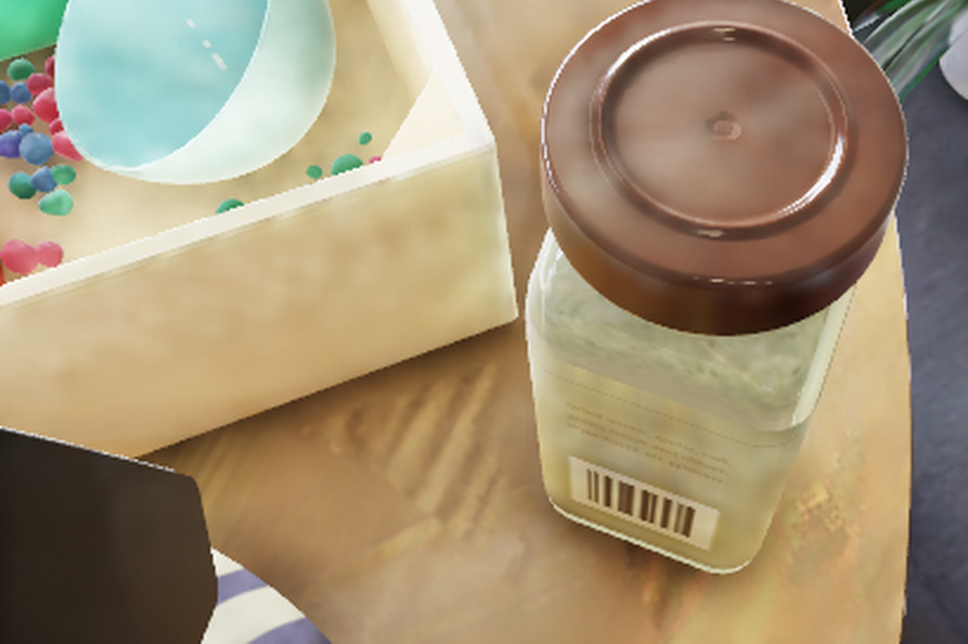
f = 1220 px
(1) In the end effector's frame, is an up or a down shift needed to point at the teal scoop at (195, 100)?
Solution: Down.
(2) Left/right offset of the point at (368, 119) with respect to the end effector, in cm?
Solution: Left: 5.5 centimetres.
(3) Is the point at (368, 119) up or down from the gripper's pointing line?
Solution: Down.
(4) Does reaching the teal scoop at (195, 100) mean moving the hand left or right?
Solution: Left.
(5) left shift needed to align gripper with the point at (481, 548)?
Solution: Yes.
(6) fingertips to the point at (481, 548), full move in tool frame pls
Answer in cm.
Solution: Left: 2.5 centimetres, down: 9.4 centimetres, forward: 10.8 centimetres.
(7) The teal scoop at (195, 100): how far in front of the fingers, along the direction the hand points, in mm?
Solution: 184 millimetres.
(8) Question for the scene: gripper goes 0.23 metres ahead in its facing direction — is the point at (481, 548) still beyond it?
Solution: No.
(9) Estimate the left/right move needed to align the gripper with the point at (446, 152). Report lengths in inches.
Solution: Left: 1.1 inches.
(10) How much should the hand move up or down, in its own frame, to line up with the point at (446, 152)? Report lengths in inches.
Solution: Down: 0.6 inches.
